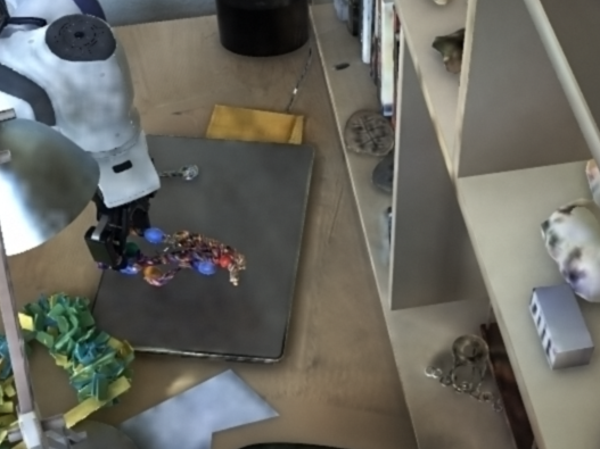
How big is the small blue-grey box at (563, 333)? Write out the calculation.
Physical span ≈ 6.1 cm
Edge pixels: (547, 286), (575, 367)
Span in the image = √((575 - 547)² + (367 - 286)²) = 86 px
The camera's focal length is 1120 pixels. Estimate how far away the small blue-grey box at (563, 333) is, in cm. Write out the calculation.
Depth = focal length · physical span / span in the image = 1120 · 6.1 / 86 = 79.4 cm
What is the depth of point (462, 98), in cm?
85.0
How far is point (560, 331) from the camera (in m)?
0.783
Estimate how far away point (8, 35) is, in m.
1.194
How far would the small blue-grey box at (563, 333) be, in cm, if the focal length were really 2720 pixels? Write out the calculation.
Depth = focal length · physical span / span in the image = 2720 · 6.1 / 86 = 192.9 cm
